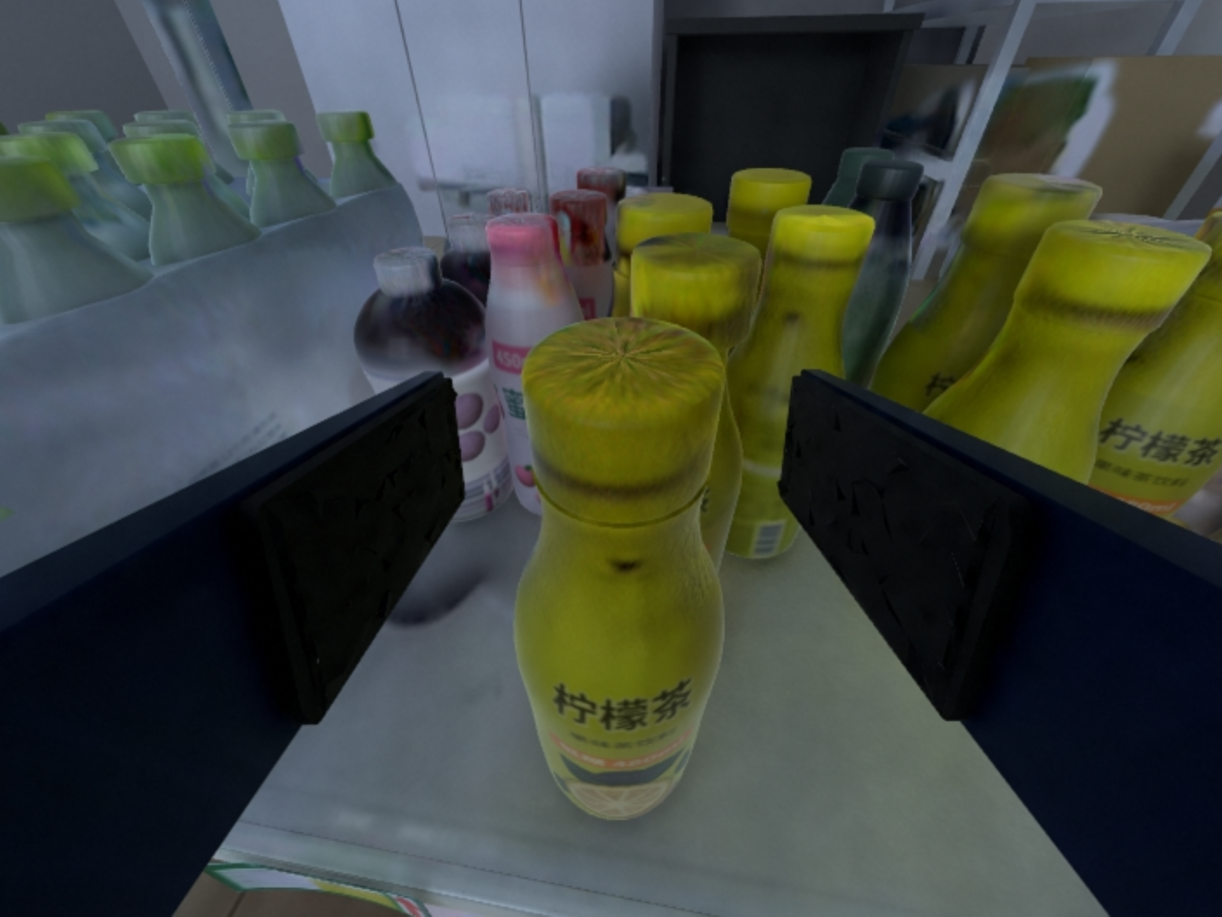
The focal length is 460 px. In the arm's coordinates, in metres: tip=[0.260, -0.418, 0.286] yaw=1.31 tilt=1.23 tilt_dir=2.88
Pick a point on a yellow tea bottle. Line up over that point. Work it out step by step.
Yellow tea bottle: at (1080, 290)
Going straight down, the gripper lands at: (621, 767)
Error right in the image ≈ 0.158 m
Error up in the image ≈ 0.082 m
Image right, in the arm's axes = (cos(yaw), sin(yaw)) = (cos(1.31), sin(1.31)) = (0.258, 0.966)
Image up, in the arm's axes = (-sin(yaw), cos(yaw)) = (-0.966, 0.258)
Move = error right × image right + error up × image up = 0.158 × (0.258, 0.966) + 0.082 × (-0.966, 0.258) = (-0.038, 0.174) m
New position = tip + move = (0.260, -0.418) + (-0.038, 0.174) = (0.222, -0.244) m
Length of the move = √((-0.038)² + 0.174²) = 0.178 m
Lined up before moving (within 0.02 m)? 0.178 ≥ 0.02, so no
